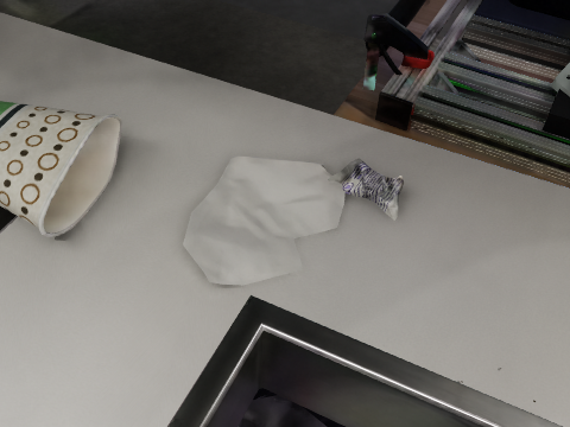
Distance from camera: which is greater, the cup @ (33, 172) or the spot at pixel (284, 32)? spot at pixel (284, 32)
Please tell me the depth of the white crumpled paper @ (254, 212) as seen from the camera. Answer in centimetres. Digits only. 45.0
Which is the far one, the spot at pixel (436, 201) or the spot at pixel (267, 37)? spot at pixel (267, 37)
